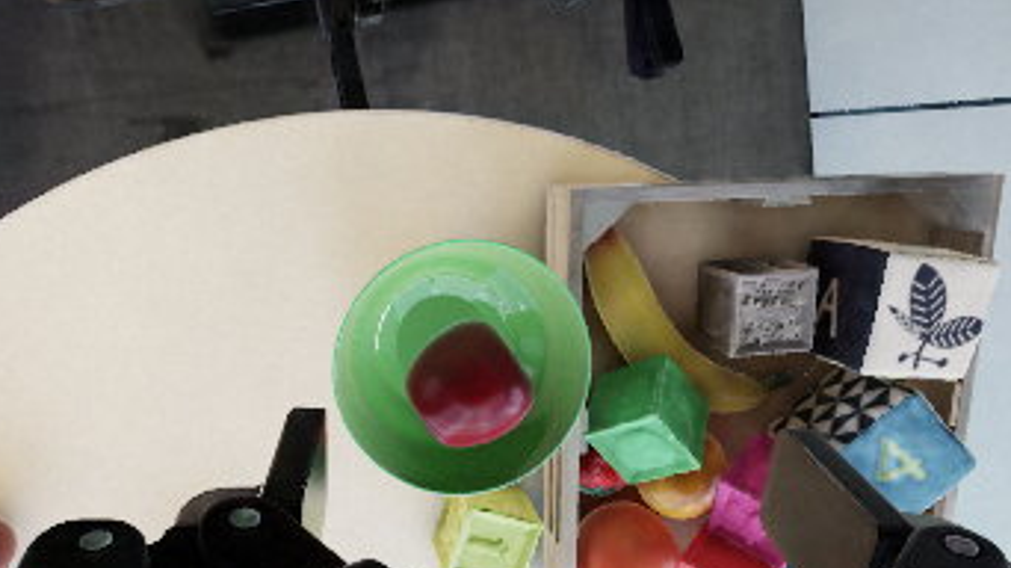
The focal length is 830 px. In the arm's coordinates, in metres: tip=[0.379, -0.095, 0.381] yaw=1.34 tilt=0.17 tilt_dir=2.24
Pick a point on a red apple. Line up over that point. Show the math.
Red apple: pixel (468, 368)
Going straight down, the gripper lands at: (402, 257)
Offset right in the image ~ 0.043 m
Offset up in the image ~ -0.066 m
Image right, in the arm's axes = (cos(yaw), sin(yaw)) = (cos(1.34), sin(1.34)) = (0.229, 0.973)
Image up, in the arm's axes = (-sin(yaw), cos(yaw)) = (-0.973, 0.229)
Move = offset right * image right + offset up * image up = 0.043 * (0.229, 0.973) + (-0.066) * (-0.973, 0.229) = (0.074, 0.027) m
Target = tip + move = (0.379, -0.095) + (0.074, 0.027) = (0.453, -0.068) m
Distance to move = sqrt(0.074**2 + 0.027**2) = 0.079 m
Lined up before moving (within 0.02 m)? 0.079 >= 0.02, so no
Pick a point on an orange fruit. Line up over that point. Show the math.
Orange fruit: pixel (619, 560)
Going straight down, the gripper lands at: (402, 257)
Offset right in the image ~ 0.152 m
Offset up in the image ~ -0.196 m
Image right, in the arm's axes = (cos(yaw), sin(yaw)) = (cos(1.34), sin(1.34)) = (0.229, 0.973)
Image up, in the arm's axes = (-sin(yaw), cos(yaw)) = (-0.973, 0.229)
Move = offset right * image right + offset up * image up = 0.152 * (0.229, 0.973) + (-0.196) * (-0.973, 0.229) = (0.226, 0.103) m
Target = tip + move = (0.379, -0.095) + (0.226, 0.103) = (0.605, 0.008) m
Distance to move = sqrt(0.226**2 + 0.103**2) = 0.248 m
Lined up before moving (within 0.02 m)? 0.248 >= 0.02, so no
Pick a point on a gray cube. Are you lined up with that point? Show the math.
Gray cube: pixel (784, 300)
Going straight down, the gripper lands at: (402, 257)
Offset right in the image ~ 0.246 m
Offset up in the image ~ -0.024 m
Image right, in the arm's axes = (cos(yaw), sin(yaw)) = (cos(1.34), sin(1.34)) = (0.229, 0.973)
Image up, in the arm's axes = (-sin(yaw), cos(yaw)) = (-0.973, 0.229)
Move = offset right * image right + offset up * image up = 0.246 * (0.229, 0.973) + (-0.024) * (-0.973, 0.229) = (0.080, 0.234) m
Target = tip + move = (0.379, -0.095) + (0.080, 0.234) = (0.459, 0.139) m
Distance to move = sqrt(0.080**2 + 0.234**2) = 0.247 m
Lined up (within 0.02 m)? 0.247 >= 0.02, so no
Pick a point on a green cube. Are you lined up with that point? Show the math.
Green cube: pixel (654, 400)
Going straight down, the gripper lands at: (402, 257)
Offset right in the image ~ 0.159 m
Offset up in the image ~ -0.085 m
Image right, in the arm's axes = (cos(yaw), sin(yaw)) = (cos(1.34), sin(1.34)) = (0.229, 0.973)
Image up, in the arm's axes = (-sin(yaw), cos(yaw)) = (-0.973, 0.229)
Move = offset right * image right + offset up * image up = 0.159 * (0.229, 0.973) + (-0.085) * (-0.973, 0.229) = (0.119, 0.135) m
Target = tip + move = (0.379, -0.095) + (0.119, 0.135) = (0.498, 0.040) m
Distance to move = sqrt(0.119**2 + 0.135**2) = 0.180 m
Lined up (within 0.02 m)? 0.180 >= 0.02, so no
